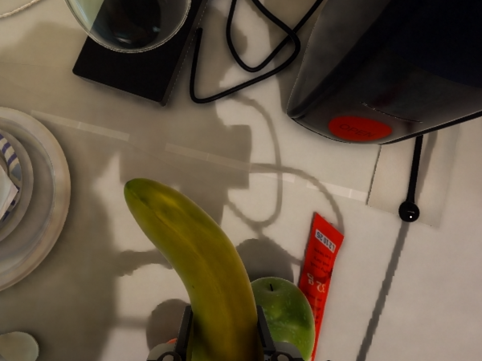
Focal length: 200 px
* **the cream spoon near x=18, y=354 L-R distance from jaws (centimetres; count right as positive):** -23.5
* **wrist cam up-down from the gripper's centerline to the cream spoon near x=18, y=354 (centimetres; positive means up):** -11.3
* **gripper advance to level with the cream spoon near x=18, y=354 (centimetres):** 10.9
